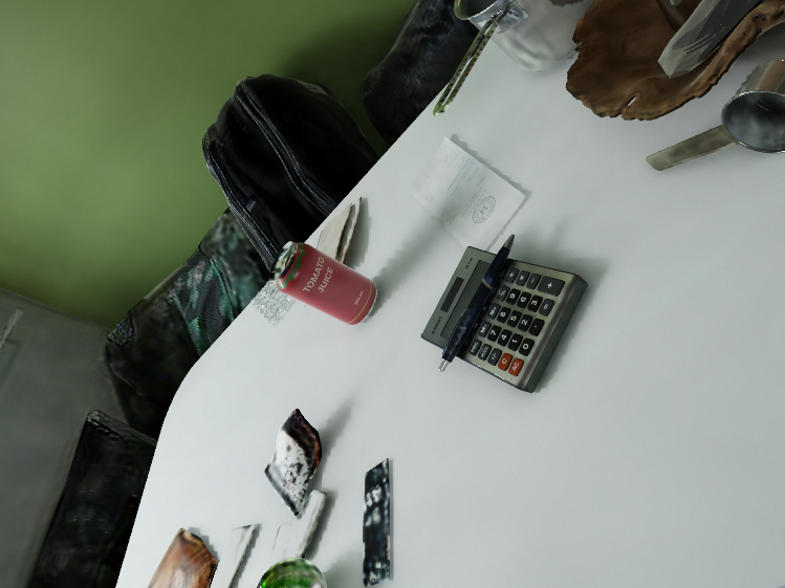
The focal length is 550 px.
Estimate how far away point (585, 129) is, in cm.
52.9
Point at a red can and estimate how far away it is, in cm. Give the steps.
Pixel: (353, 301)
Endpoints: (275, 258), (373, 307)
Size in pixels = sqrt((373 - 275)^2 + (307 - 258)^2) = 110 px
True size ≈ 13.3 cm
Depth = focal length * true size / size in pixels = 550 * 13.3 / 110 = 66.5 cm
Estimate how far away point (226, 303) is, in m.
1.652
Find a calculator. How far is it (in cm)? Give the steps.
Pixel: (517, 326)
Endpoints: (493, 376), (550, 268)
Size in pixels = sqrt((550 - 493)^2 + (376 - 268)^2) = 122 px
True size ≈ 10.1 cm
Depth = focal length * true size / size in pixels = 550 * 10.1 / 122 = 45.5 cm
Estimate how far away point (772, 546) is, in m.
0.270
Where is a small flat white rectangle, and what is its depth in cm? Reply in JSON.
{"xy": [289, 542], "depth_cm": 59.2}
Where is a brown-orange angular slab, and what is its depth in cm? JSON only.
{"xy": [187, 551], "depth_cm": 76.9}
